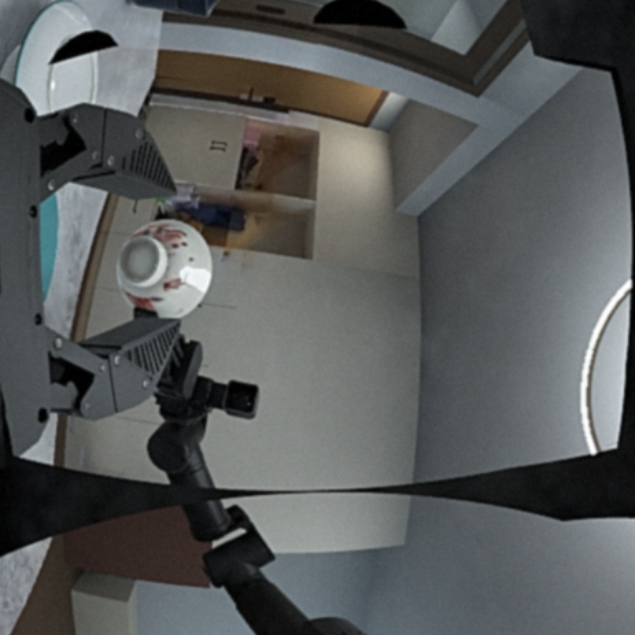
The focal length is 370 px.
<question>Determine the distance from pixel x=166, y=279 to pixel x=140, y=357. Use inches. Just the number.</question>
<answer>8.1</answer>
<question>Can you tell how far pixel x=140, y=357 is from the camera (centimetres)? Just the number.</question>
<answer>14.7</answer>
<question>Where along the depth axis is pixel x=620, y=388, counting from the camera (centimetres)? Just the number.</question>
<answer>119.2</answer>
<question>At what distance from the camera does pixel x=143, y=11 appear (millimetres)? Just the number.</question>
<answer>491</answer>
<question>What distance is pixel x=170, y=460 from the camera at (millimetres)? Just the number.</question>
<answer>533</answer>
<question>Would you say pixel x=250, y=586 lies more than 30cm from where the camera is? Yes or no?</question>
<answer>Yes</answer>
